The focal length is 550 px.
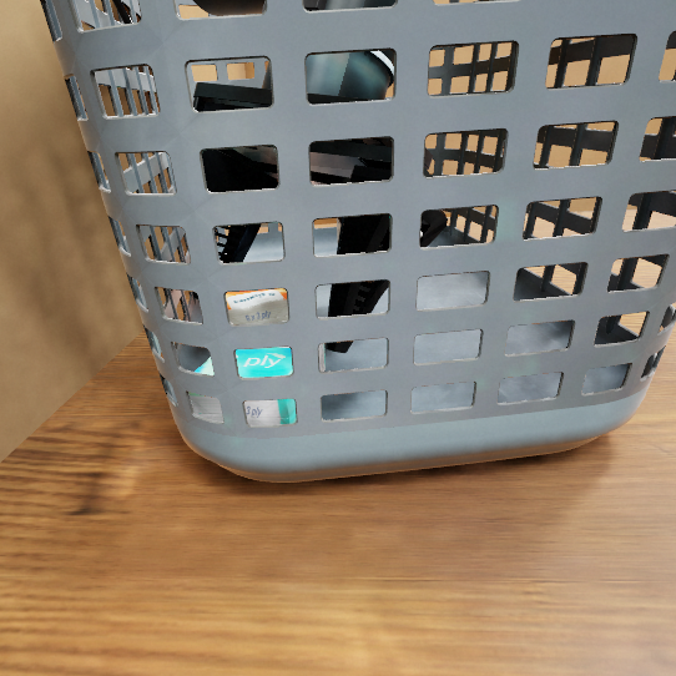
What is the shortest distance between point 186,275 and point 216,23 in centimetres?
7.4

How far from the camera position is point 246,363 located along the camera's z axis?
0.255 metres

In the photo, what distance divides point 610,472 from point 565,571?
7.2 cm

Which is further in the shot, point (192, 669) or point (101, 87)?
point (101, 87)

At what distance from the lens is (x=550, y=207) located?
0.360 m

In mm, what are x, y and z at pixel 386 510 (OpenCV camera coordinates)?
(20, 75, 235)

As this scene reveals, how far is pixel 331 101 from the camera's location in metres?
0.224

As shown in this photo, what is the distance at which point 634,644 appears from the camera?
0.175m

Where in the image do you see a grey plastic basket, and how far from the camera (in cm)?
(478,312), 19.9 cm

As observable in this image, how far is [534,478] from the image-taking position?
253mm

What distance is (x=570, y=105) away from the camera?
0.171m

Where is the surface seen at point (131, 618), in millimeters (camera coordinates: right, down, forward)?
(-73, 100, 186)

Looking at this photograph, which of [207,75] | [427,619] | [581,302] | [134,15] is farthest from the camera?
[207,75]

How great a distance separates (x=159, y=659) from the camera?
0.171 meters

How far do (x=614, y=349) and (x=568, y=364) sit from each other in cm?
1.8

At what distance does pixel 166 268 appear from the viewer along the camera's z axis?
184 millimetres

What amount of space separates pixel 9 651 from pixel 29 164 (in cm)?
26.7

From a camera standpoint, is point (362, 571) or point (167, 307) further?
point (167, 307)
